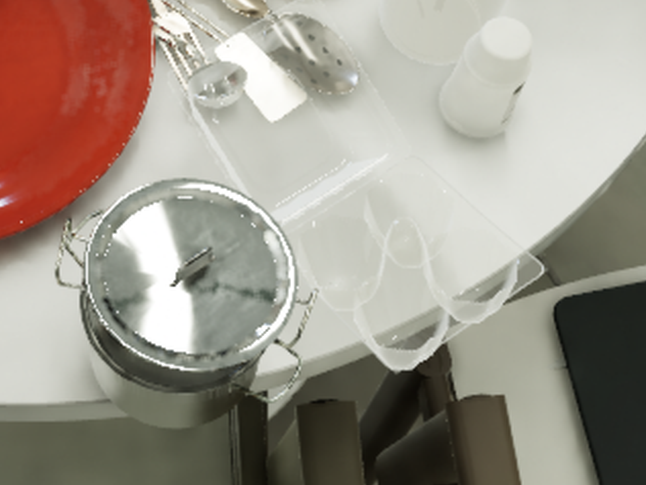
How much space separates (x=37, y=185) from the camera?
75.3cm

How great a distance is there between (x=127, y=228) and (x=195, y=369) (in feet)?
0.259

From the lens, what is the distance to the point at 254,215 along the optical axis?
676 mm

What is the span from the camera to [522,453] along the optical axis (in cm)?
107.9

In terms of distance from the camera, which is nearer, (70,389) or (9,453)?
(70,389)

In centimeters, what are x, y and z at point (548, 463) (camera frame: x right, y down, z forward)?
(17.3, 16.9, 108.3)

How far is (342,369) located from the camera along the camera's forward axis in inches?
60.20

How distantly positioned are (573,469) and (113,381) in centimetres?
51.0

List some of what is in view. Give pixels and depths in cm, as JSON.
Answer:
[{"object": "large red plate", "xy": [3, 150], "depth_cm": 77.0}, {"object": "steel pot", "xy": [227, 391], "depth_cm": 68.8}, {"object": "pot lid", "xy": [144, 260], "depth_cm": 65.3}]

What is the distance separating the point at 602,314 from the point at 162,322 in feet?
1.818

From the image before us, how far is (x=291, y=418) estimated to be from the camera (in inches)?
58.95

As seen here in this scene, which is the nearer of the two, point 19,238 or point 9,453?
point 19,238

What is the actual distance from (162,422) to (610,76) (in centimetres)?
34.6

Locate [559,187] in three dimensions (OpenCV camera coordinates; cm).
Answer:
(13.5, -3.2, 81.0)

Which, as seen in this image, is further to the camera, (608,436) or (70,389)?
(608,436)

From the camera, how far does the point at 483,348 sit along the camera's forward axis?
109.4 cm

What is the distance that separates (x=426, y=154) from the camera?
0.808 metres

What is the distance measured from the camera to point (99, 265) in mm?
647
